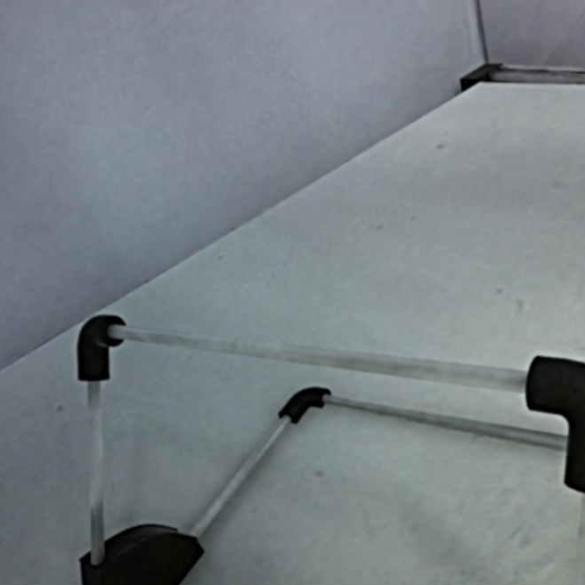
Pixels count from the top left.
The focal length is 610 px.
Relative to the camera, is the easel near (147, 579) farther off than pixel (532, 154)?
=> no
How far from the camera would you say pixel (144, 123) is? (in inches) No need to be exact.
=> about 19 in
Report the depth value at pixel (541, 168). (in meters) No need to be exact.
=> about 0.42 m
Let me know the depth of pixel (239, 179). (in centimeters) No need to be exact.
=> about 54 cm
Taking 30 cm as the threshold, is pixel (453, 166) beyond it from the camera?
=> yes
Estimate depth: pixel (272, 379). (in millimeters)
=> about 324 mm
